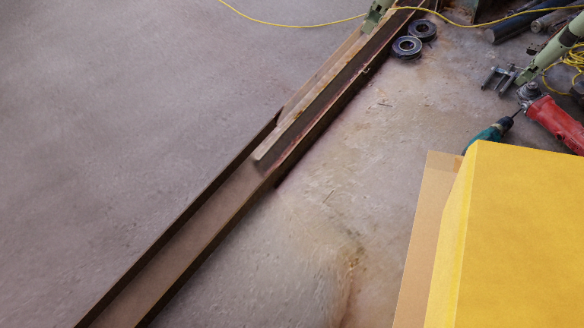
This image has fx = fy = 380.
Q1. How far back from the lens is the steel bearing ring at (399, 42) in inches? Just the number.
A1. 51.5

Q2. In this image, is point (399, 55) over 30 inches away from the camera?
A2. yes

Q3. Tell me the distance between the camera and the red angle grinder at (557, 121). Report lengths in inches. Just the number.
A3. 39.5

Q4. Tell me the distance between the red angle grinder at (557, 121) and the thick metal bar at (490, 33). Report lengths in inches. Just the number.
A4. 15.9

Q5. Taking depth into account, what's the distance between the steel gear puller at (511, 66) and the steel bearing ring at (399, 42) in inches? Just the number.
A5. 14.0

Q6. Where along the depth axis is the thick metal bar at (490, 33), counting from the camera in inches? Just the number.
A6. 49.1

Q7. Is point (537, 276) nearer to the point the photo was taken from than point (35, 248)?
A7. yes

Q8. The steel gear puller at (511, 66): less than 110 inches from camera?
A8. yes

